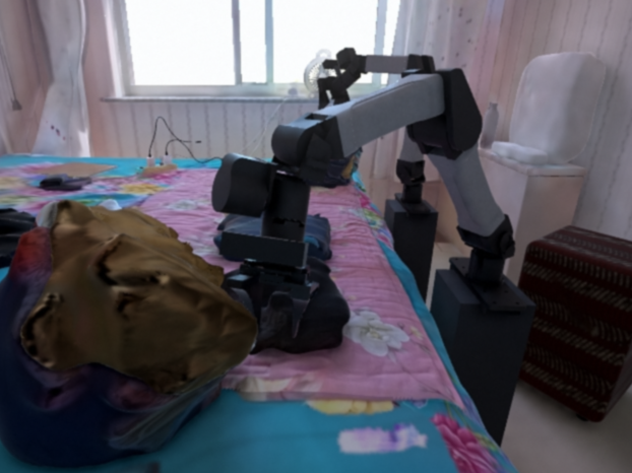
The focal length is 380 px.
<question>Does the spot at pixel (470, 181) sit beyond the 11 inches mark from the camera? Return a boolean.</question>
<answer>true</answer>
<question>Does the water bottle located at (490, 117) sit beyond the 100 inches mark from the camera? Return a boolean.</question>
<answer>false</answer>
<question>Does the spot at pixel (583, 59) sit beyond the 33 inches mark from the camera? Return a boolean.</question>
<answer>true</answer>
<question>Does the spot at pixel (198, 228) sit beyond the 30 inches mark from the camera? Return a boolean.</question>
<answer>true</answer>
